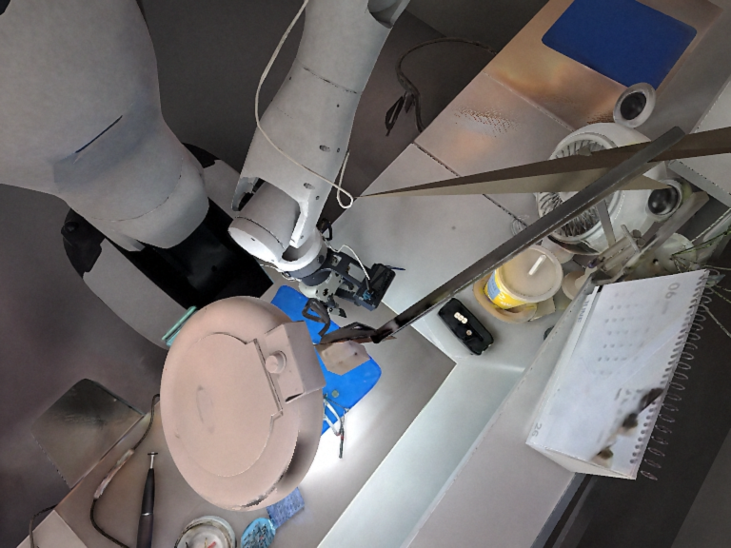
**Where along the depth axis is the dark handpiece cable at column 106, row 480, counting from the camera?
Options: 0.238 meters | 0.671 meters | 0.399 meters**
0.671 meters

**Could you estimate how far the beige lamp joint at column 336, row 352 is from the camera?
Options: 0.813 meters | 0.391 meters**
0.391 meters

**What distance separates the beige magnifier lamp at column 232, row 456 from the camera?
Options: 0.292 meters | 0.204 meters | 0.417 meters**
0.417 meters

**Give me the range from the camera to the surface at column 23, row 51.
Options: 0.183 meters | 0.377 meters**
0.377 meters

